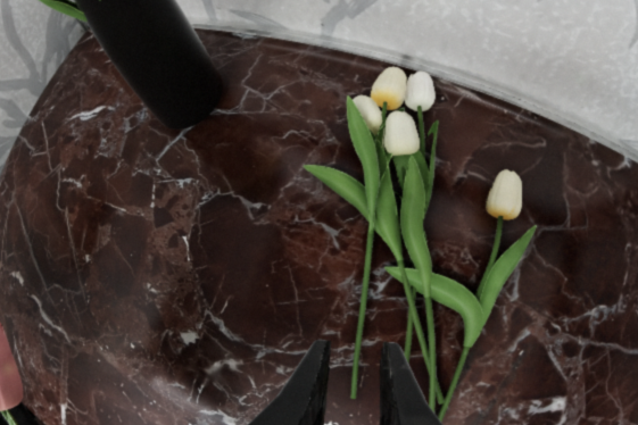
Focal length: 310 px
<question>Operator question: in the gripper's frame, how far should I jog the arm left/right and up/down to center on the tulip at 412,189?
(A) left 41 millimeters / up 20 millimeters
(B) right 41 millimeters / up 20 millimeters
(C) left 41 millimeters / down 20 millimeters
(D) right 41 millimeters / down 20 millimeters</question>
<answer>D</answer>
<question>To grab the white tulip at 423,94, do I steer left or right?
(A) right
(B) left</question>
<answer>A</answer>
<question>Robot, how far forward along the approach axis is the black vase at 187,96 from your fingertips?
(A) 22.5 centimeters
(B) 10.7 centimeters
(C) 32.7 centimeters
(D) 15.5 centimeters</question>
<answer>A</answer>
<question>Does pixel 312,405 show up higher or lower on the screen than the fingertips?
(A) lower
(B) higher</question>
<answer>A</answer>
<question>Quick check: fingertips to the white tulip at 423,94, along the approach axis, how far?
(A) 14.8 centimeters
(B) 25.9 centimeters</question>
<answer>B</answer>
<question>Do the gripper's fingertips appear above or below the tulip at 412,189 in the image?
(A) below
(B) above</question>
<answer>A</answer>
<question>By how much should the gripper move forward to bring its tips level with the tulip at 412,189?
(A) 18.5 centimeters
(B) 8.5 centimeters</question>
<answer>A</answer>
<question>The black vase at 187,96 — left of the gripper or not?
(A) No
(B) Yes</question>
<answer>B</answer>
